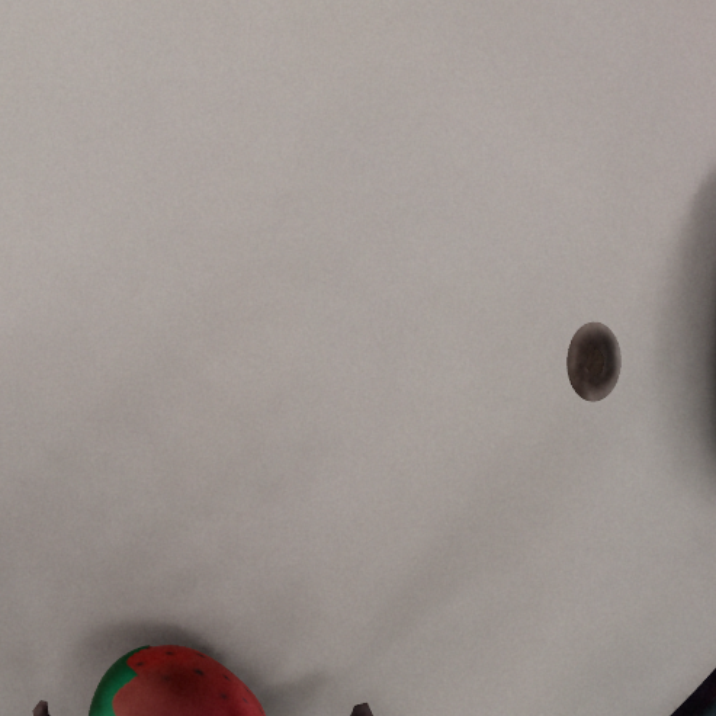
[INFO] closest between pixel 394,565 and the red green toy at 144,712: red green toy at 144,712
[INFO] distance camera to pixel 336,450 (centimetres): 11.6
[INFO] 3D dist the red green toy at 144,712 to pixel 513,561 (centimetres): 10.2
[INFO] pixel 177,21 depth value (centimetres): 9.2
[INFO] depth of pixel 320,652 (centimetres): 12.6
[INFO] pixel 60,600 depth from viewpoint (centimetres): 10.4
